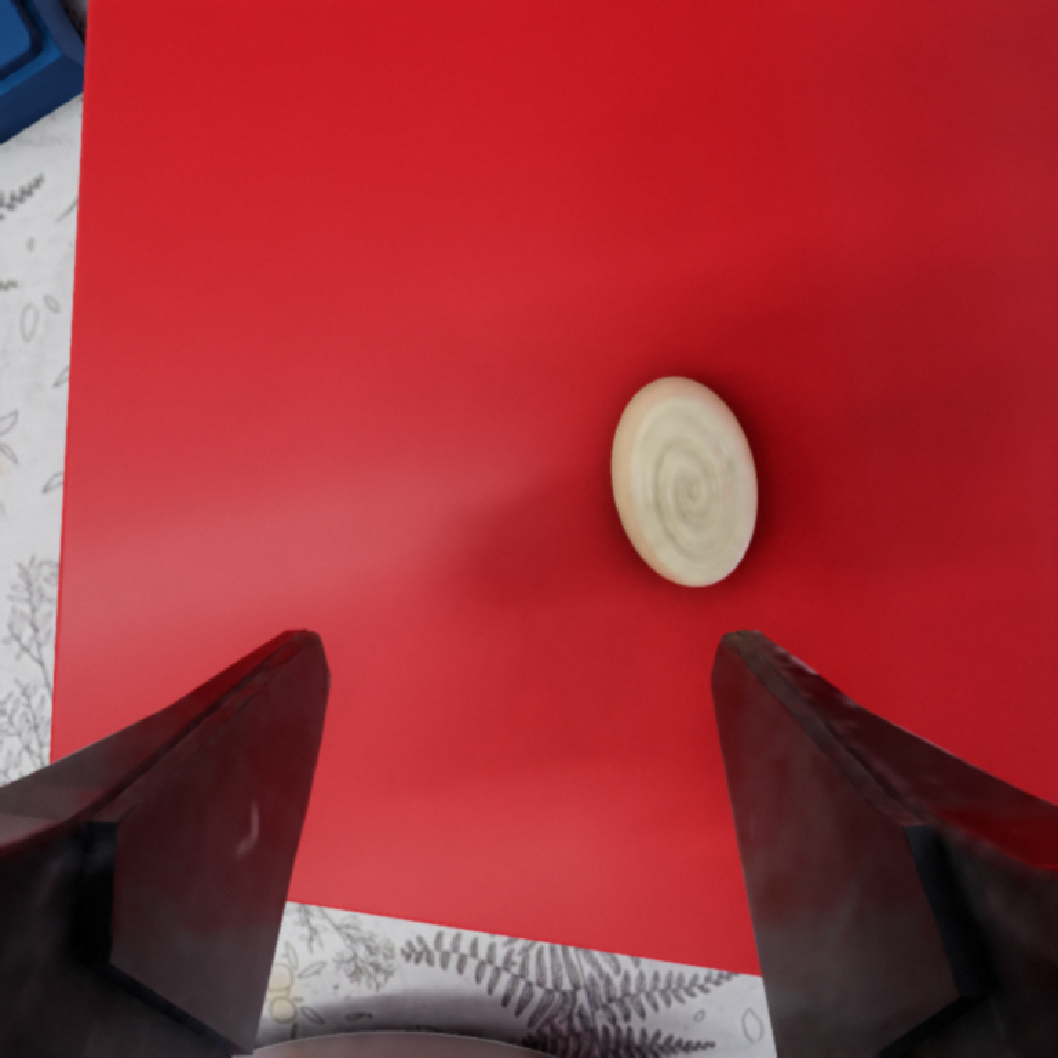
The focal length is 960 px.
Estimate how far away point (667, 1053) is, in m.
0.279
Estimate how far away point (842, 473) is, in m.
0.183
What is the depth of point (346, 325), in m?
0.184
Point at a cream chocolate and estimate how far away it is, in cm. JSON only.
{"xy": [672, 448], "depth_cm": 17.0}
